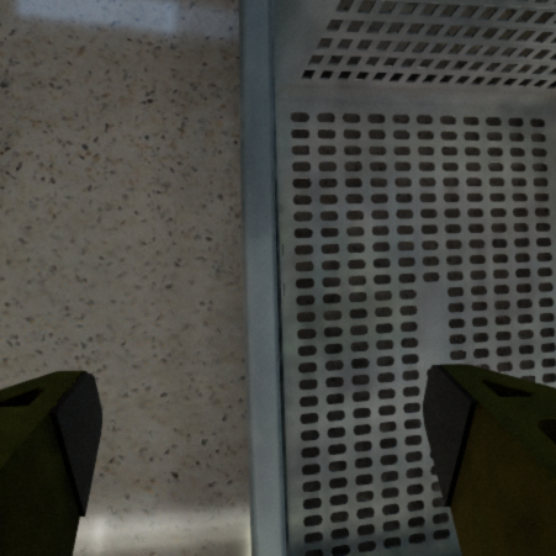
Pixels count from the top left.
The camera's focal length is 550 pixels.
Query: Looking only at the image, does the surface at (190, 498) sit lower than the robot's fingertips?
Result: Yes.
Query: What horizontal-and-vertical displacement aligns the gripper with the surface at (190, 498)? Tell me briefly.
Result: Just 36 mm left and 200 mm down.
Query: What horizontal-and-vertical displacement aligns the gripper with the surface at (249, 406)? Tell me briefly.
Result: Just 3 mm left and 81 mm down.
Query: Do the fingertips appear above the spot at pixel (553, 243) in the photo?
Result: No.
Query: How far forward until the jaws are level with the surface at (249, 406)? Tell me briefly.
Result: About 70 mm, forward only.
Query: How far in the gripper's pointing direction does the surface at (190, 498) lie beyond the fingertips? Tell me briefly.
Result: Around 114 mm to go.
